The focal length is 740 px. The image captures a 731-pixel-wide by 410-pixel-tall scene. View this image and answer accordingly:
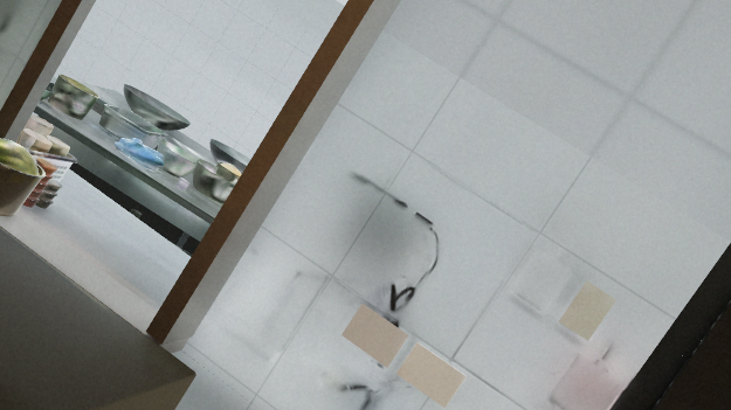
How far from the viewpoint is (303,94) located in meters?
1.425

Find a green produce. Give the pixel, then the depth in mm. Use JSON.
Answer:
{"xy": [13, 153], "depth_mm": 1591}

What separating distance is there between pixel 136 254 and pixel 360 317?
2.646 feet

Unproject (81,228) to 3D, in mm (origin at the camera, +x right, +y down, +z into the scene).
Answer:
(-746, 63, 1948)

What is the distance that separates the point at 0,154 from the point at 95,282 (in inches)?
13.05

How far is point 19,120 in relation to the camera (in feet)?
5.588

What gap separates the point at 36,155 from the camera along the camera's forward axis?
1.874 m

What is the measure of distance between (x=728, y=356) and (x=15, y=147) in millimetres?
1492

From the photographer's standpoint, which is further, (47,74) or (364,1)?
(47,74)

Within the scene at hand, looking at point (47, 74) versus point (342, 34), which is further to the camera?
point (47, 74)

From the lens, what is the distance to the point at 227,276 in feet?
5.125

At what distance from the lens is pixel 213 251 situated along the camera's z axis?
1447 mm

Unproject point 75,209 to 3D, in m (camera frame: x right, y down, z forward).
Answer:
(-0.806, 0.015, 2.065)

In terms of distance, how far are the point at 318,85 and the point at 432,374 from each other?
1.988 feet

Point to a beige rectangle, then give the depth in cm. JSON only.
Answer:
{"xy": [429, 381], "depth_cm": 145.3}

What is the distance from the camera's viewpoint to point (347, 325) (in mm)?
1507

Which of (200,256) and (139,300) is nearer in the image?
(200,256)

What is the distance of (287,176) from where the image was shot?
1534 millimetres

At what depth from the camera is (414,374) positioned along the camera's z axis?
4.794 ft
